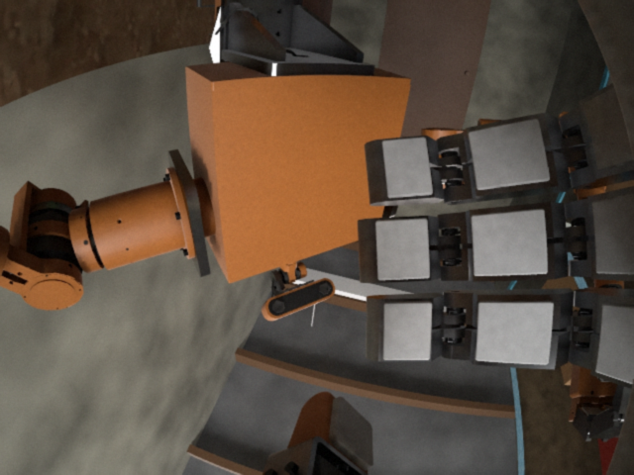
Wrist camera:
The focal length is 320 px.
Prompt: which of the point at column 39, row 267 and the point at column 347, row 390 does the camera see from farther away
Response: point at column 347, row 390

Prompt: Next, the distance between the point at column 129, row 247 and the point at column 347, row 390. [centimeters] Round it.
Response: 176

Prompt: camera to the point at column 123, row 372 distance pls
[centimeters] Round it.
Response: 81

Prompt: how much farther is the point at column 209, row 176 compared to the point at column 401, row 280
[centimeters] Round it.
Response: 26

Prompt: Next: the point at column 129, row 247 or the point at column 458, row 196, which is closer to the camera?
Response: point at column 458, row 196

